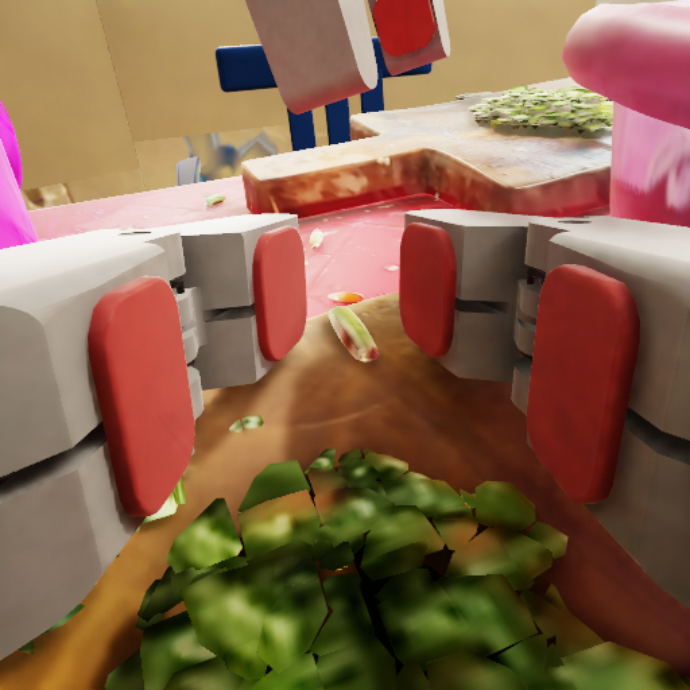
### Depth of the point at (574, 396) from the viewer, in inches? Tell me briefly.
The point at (574, 396) has a depth from the camera of 2.6 in.

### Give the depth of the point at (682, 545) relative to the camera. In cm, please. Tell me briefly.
Seen from the camera, the point at (682, 545) lies at a depth of 5.4 cm.

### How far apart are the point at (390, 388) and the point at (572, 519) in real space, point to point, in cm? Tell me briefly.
Measured point to point, the point at (390, 388) and the point at (572, 519) are 5.4 cm apart.

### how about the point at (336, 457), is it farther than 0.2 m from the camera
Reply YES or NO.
NO

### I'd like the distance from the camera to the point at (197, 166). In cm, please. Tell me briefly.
The camera sees the point at (197, 166) at a depth of 85.6 cm.

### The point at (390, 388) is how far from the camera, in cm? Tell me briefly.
The estimated depth of the point at (390, 388) from the camera is 13.4 cm.

